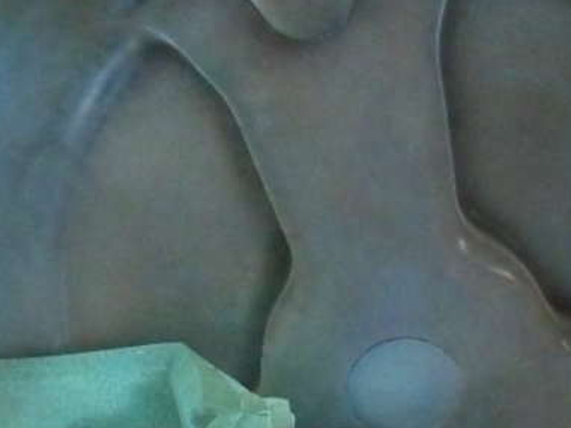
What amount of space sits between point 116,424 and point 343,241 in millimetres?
67

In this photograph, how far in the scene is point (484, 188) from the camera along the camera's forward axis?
0.118 meters

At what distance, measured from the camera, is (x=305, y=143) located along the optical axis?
0.108m

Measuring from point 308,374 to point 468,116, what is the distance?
0.243 ft

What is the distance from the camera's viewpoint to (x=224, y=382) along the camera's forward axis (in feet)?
0.299

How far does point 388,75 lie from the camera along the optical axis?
4.02 inches

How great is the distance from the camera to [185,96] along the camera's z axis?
0.419 ft

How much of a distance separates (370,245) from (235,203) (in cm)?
4.0

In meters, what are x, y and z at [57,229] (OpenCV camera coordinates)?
(-0.069, 0.006, 0.140)

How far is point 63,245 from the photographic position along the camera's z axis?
14.2 cm

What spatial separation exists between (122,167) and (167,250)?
0.027 metres

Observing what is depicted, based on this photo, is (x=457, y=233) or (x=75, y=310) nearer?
(x=457, y=233)

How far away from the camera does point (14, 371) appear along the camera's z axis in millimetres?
96

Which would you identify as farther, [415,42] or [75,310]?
[75,310]

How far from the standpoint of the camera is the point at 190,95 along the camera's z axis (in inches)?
5.02

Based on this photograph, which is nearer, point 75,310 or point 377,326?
point 377,326

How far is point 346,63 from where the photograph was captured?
10.3cm

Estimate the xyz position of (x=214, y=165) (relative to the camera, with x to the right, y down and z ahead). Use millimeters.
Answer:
(-19, -13, 130)

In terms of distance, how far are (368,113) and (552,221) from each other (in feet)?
0.189

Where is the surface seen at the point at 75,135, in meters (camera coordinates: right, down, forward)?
(-0.059, -0.021, 0.130)
